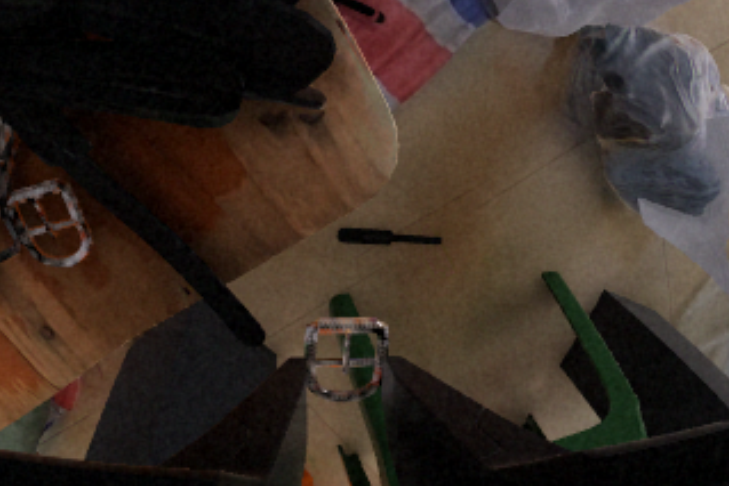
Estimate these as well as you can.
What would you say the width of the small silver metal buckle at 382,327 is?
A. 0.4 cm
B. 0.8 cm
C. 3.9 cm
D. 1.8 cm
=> D
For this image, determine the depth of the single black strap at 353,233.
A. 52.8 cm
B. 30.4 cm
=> A
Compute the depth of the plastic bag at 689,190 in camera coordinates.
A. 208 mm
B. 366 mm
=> B
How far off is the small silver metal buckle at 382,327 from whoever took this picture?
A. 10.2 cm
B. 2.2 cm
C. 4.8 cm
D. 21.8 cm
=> A
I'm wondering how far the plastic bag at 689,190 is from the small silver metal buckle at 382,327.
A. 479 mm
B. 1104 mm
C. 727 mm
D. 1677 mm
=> A
